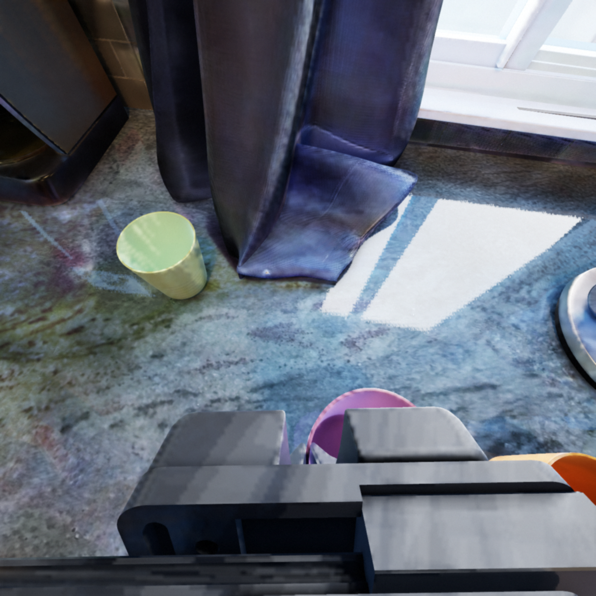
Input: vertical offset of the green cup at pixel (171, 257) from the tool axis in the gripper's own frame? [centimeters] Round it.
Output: In the end effector's frame, the vertical correction needed to align with the green cup at pixel (171, 257) is 6 centimeters up.
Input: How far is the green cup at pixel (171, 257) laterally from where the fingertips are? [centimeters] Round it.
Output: For the green cup at pixel (171, 257): 16 centimeters to the left.
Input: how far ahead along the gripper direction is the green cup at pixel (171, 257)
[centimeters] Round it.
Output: 23 centimeters more.
